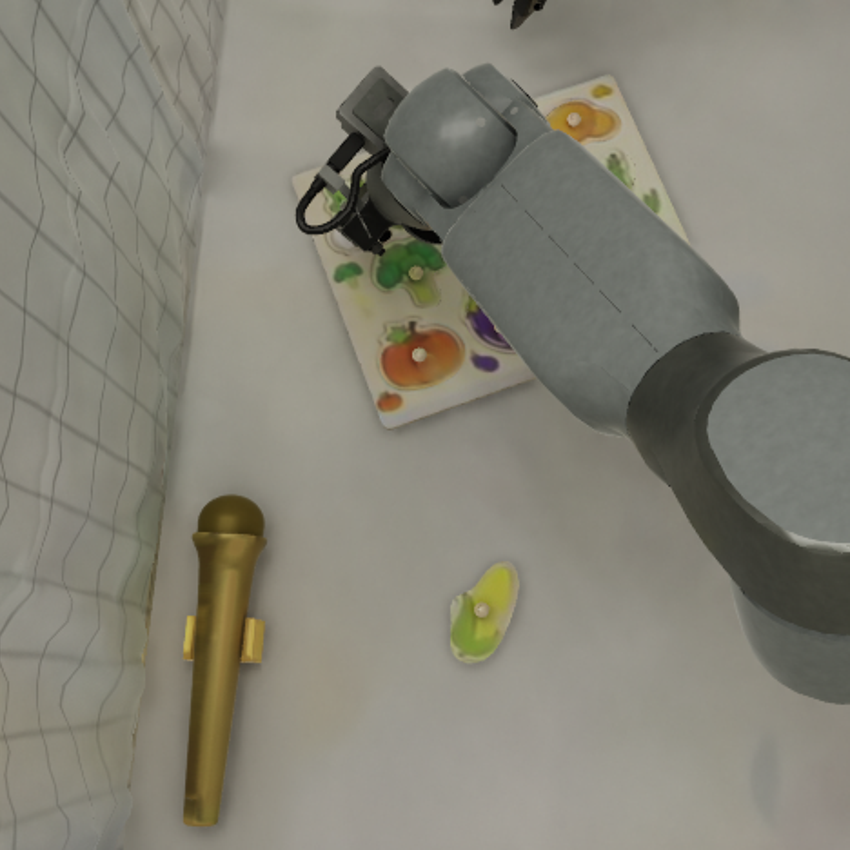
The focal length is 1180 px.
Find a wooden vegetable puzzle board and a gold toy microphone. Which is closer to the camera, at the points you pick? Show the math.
Wooden vegetable puzzle board: at (491, 373), depth ≈ 97.4 cm
Gold toy microphone: at (215, 643), depth ≈ 87.1 cm
Compare the depths: 87.1 < 97.4
Closer: gold toy microphone
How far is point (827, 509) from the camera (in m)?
0.42
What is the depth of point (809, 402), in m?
0.45
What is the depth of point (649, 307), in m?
0.54
